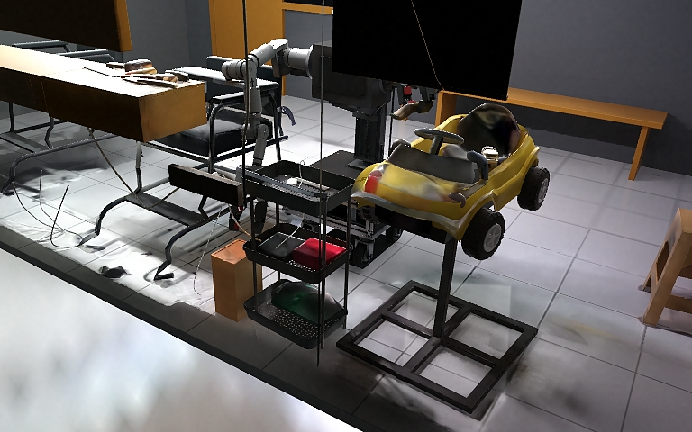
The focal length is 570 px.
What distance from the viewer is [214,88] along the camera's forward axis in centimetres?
320.3

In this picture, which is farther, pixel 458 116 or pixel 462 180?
pixel 458 116

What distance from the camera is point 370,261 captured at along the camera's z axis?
2876mm

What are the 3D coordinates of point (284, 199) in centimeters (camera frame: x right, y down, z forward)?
(-22.1, -6.0, 203.3)

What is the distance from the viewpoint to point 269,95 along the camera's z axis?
9.592 ft

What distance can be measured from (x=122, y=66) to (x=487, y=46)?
5.926ft

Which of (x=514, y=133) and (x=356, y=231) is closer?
(x=514, y=133)

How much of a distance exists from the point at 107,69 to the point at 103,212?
0.748 meters

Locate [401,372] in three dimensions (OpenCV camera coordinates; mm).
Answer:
(207, 584, 2121)

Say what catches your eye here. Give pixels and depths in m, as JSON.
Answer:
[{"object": "black cart tray", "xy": [312, 206], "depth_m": 1.968}, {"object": "yellow toy car", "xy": [459, 195], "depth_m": 1.659}, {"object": "brown stool", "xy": [674, 265], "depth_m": 2.364}]

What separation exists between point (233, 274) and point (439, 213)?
1.001 meters

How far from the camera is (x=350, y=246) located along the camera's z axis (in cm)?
225.9

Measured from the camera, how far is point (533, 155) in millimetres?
2008

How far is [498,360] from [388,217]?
33.71 inches

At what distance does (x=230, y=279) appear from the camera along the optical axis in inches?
91.47

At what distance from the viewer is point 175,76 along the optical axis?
2332mm

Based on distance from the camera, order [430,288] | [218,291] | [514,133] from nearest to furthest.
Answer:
[514,133], [218,291], [430,288]

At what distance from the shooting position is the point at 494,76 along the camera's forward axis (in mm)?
1410
